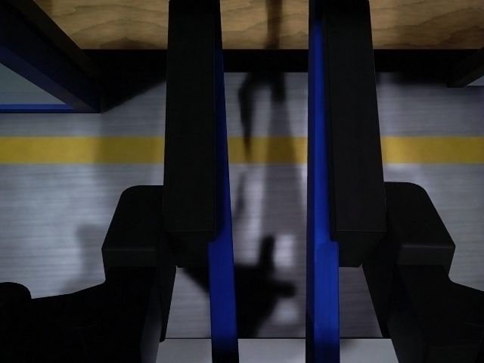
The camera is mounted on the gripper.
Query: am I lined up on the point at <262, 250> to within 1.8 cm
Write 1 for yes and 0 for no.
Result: 0
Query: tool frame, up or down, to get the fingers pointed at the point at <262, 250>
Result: down
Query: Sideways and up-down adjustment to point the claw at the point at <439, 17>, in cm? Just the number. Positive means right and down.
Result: [6.7, -0.7]
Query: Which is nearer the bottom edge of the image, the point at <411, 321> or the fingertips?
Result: the point at <411, 321>
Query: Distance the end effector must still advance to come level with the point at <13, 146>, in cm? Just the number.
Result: 7.6
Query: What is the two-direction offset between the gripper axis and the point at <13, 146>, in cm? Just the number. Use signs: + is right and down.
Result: [-7.4, 1.8]
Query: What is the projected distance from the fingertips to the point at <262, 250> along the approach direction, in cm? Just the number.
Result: 5.9
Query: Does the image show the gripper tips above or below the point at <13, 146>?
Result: below
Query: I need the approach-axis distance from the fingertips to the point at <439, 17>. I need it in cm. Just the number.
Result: 13.0
